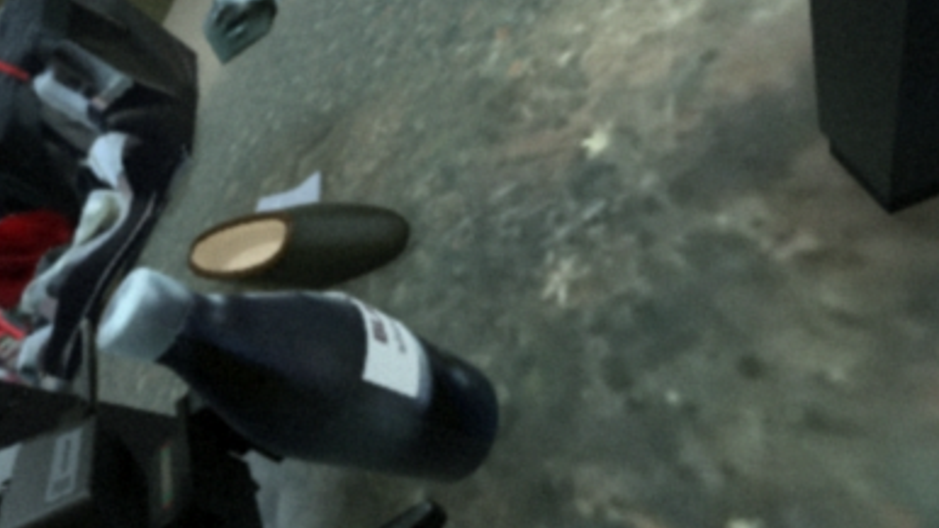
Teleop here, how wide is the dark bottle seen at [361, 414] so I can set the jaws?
6.6 cm, roughly.
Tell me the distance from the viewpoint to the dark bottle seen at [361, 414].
It's about 17.8 cm away.
